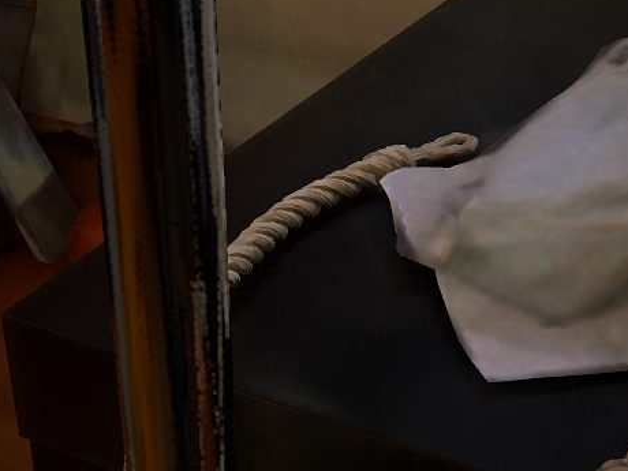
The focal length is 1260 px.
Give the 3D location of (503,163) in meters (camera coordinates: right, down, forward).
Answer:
(0.068, -0.026, 0.454)

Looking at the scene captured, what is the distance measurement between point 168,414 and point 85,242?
1054mm

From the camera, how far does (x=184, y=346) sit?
0.243 meters

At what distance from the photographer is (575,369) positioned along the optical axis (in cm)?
36.8

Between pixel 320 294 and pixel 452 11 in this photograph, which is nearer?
pixel 320 294

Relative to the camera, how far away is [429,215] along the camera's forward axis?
430 millimetres

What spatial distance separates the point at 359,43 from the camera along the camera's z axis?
1409mm

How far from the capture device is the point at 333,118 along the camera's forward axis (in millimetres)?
541

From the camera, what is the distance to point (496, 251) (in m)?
0.411

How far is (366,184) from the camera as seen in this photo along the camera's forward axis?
466 millimetres

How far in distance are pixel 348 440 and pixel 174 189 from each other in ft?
0.488

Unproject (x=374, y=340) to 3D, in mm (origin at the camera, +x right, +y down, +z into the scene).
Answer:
(19, 33, 391)

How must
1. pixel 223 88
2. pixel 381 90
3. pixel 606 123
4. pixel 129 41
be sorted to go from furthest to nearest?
pixel 223 88
pixel 381 90
pixel 606 123
pixel 129 41

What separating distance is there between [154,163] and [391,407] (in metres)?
0.159

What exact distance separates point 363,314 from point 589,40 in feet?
0.907

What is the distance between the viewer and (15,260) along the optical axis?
1346 millimetres

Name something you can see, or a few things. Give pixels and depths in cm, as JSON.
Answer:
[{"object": "clothes rack", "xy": [130, 22], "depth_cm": 21.1}]

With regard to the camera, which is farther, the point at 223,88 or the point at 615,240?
the point at 223,88
